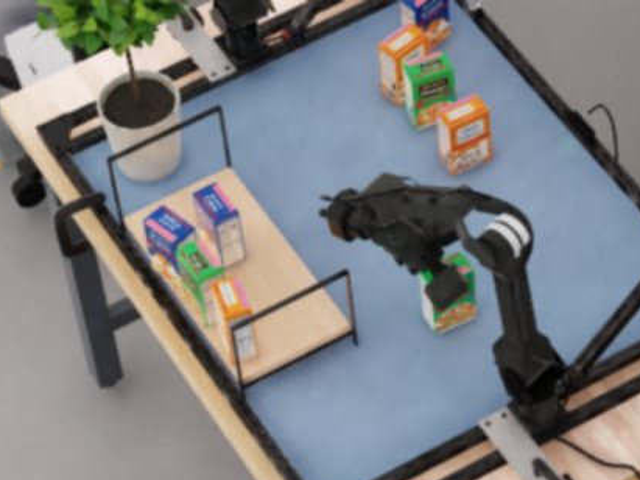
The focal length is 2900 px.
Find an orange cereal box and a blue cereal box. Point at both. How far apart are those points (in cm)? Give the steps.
Orange cereal box: pixel (455, 134), depth ≈ 468.0 cm
Blue cereal box: pixel (218, 229), depth ≈ 453.0 cm
Gap across the image ≈ 40.6 cm
Depth gap = 468.0 - 453.0 = 15.0 cm
Distance = sqrt(gap across the image^2 + depth gap^2) = sqrt(40.6^2 + 15.0^2) = 43.3 cm
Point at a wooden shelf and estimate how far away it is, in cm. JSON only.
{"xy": [293, 295], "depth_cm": 438.6}
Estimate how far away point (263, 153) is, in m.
4.815
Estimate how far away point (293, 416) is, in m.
4.471
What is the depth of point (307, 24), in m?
4.928
